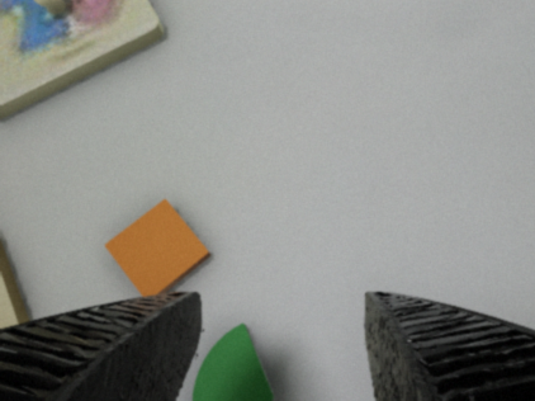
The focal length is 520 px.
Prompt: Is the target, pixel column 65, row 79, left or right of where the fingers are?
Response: Left

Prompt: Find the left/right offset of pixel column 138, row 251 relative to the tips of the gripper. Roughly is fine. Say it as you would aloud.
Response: Two inches to the left

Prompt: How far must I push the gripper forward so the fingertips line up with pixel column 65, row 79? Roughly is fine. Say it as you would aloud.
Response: Four inches

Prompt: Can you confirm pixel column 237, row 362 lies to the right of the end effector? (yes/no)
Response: No

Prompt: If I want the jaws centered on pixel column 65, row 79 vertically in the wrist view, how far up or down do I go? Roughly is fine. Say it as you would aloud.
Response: Two inches up

